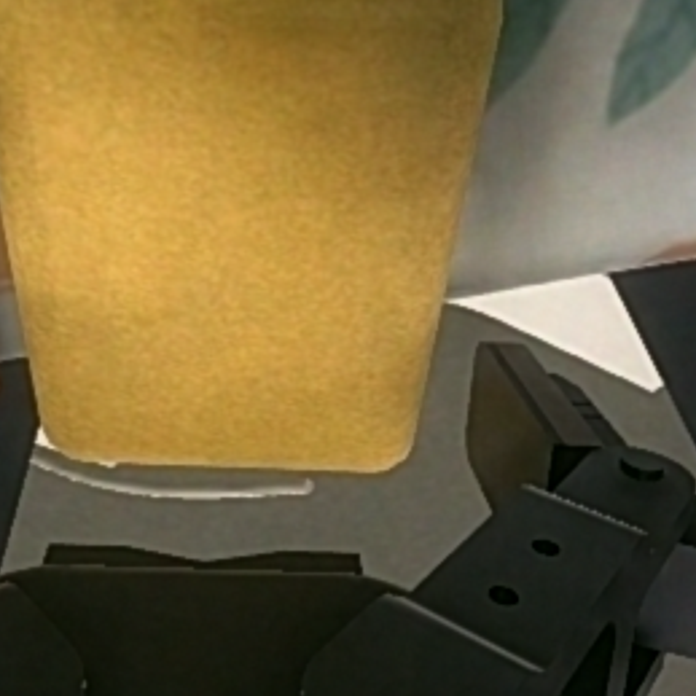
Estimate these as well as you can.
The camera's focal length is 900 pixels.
Measure the straight-line distance from the spot at 646,630 to the yellow sponge at 275,181.
A. 36 mm
B. 72 mm
B
How far from the camera would you say the spot at 57,404 is?
A. 155 mm
B. 43 mm
C. 82 mm
D. 295 mm
A
Give me the direct distance from the spot at 229,646 to the spot at 240,380.
A. 143 mm
B. 77 mm
C. 42 mm
D. 265 mm
B
